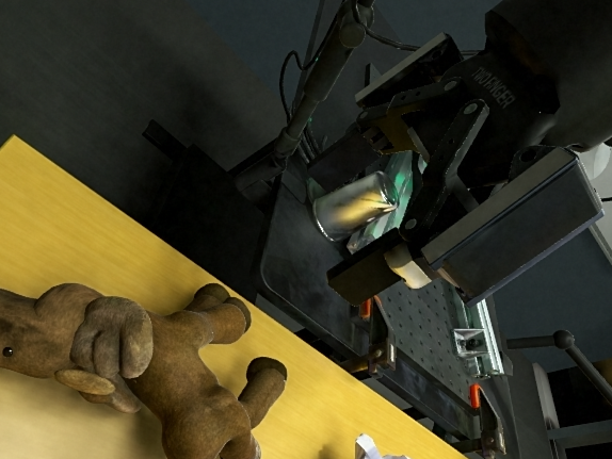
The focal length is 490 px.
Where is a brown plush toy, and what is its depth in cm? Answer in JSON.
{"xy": [117, 338], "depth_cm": 25.1}
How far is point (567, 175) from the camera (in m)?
0.158
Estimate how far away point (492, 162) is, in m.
0.193
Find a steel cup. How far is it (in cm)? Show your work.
Position in the image: (352, 214)
Opposite edges: (317, 225), (395, 186)
Span in the image = √((395 − 317)² + (225 − 186)²) = 87 px
True span ≈ 10.4 cm
Depth = focal length × true span / span in the image = 490 × 10.4 / 87 = 58.6 cm
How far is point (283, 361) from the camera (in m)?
0.460
